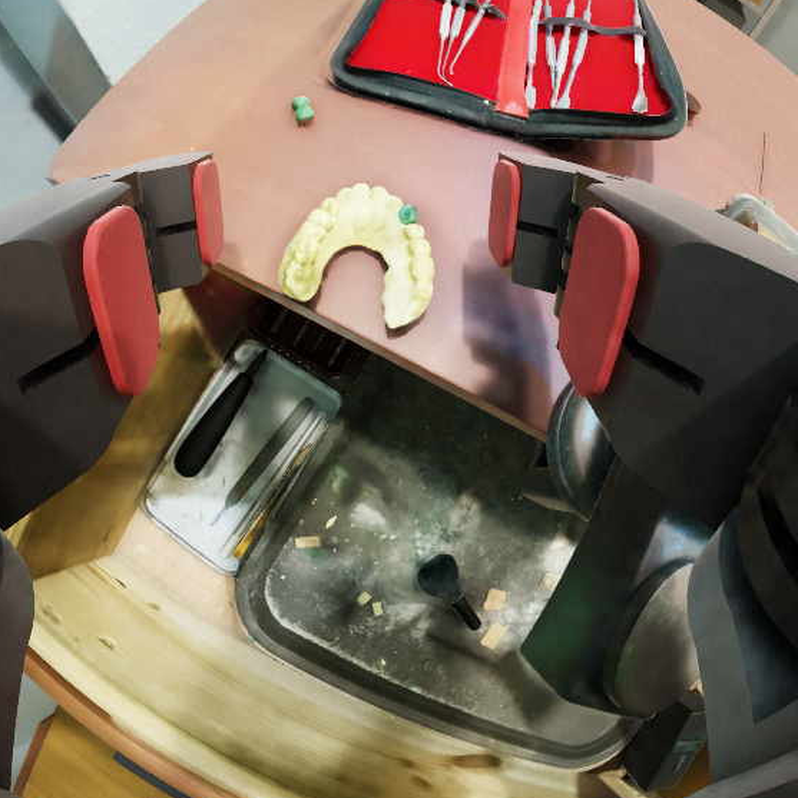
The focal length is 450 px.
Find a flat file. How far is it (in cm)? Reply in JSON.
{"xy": [272, 452], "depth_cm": 36.6}
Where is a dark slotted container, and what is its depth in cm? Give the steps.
Pixel: (260, 324)
Edge pixels: (249, 312), (350, 364)
Size in pixels = sqrt((350 - 249)^2 + (364 - 312)^2) = 114 px
True size: about 9.8 cm
Distance from the camera = focal length * true size / size in pixels = 450 * 9.8 / 114 = 38.7 cm
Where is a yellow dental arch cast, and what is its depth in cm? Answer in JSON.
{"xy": [373, 214], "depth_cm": 19.9}
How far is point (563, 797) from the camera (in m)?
0.219
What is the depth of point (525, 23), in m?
0.239
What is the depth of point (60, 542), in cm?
26.2
